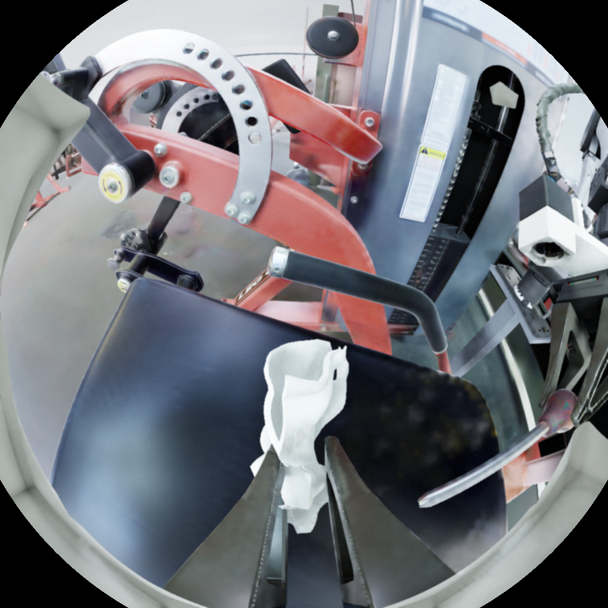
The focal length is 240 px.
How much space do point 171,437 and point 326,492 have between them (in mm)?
131

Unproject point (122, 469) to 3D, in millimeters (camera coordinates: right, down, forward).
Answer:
(-136, 124, 114)

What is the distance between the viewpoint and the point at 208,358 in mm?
201

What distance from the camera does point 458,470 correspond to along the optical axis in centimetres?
18.6

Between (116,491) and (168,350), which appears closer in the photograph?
(116,491)

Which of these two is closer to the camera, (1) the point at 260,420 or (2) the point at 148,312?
(1) the point at 260,420

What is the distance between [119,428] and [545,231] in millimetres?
308

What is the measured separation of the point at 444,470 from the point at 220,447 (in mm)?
224

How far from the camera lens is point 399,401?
0.749 ft

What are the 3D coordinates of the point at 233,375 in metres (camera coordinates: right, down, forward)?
(-0.061, 0.062, 0.198)

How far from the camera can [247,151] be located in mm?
284

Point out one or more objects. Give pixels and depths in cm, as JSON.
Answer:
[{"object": "white wipe", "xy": [303, 378], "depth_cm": 8.2}, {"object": "black handle", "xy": [344, 284], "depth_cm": 28.7}, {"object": "selector pin", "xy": [550, 421], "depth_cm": 7.2}, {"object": "black pulley", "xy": [336, 41], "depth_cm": 27.9}]

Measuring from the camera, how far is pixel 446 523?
14.1cm

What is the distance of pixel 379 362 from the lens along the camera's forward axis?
10.06 inches

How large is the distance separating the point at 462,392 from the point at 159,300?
39.3 centimetres

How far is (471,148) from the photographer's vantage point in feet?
1.58

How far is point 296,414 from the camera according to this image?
0.181 ft

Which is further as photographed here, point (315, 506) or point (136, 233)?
point (136, 233)
